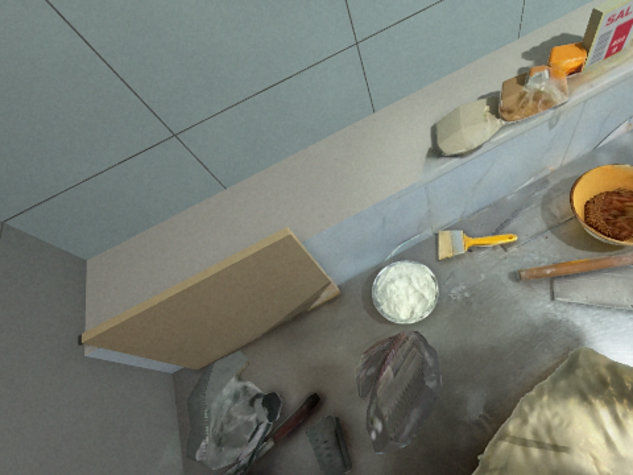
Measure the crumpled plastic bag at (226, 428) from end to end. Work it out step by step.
Actual size ≈ 21.6 cm
Opposite edges: (201, 373), (241, 460)
Apparent size = √((241 - 201)² + (460 - 373)²) = 96 px
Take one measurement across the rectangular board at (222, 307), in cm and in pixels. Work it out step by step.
Actual size ≈ 41.5 cm
Opposite edges: (133, 354), (315, 260)
Apparent size = √((315 - 133)² + (354 - 260)²) = 205 px
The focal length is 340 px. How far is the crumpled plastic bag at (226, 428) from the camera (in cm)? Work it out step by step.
Depth = focal length · actual size / apparent size = 340 · 21.6 / 96 = 76.5 cm
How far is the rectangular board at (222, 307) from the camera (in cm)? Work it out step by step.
Depth = focal length · actual size / apparent size = 340 · 41.5 / 205 = 68.8 cm
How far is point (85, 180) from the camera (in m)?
0.657
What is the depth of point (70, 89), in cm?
54.0
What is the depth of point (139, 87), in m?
0.578
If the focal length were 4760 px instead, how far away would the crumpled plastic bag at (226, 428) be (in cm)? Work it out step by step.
Depth = focal length · actual size / apparent size = 4760 · 21.6 / 96 = 1071.0 cm
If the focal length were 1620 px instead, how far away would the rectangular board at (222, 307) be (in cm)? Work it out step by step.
Depth = focal length · actual size / apparent size = 1620 · 41.5 / 205 = 328.0 cm
